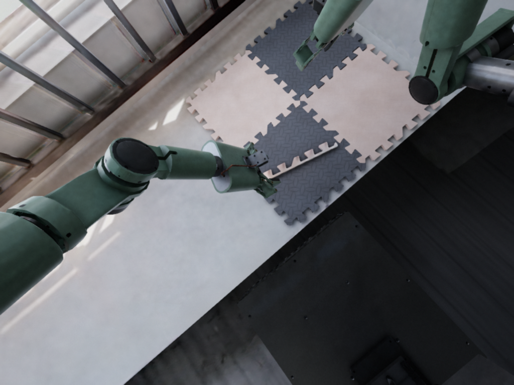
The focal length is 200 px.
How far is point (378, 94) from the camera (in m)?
0.619
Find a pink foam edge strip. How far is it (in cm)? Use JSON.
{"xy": [294, 165], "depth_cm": 61.4}
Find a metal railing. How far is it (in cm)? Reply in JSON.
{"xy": [218, 14], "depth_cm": 64.2}
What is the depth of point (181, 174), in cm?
28.4
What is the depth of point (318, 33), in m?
0.345
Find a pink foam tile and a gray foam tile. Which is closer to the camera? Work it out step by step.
Pink foam tile: at (227, 105), depth ≈ 69.4 cm
Gray foam tile: at (325, 173), depth ≈ 60.4 cm
Comparison: 60.4 < 69.4
Closer: gray foam tile
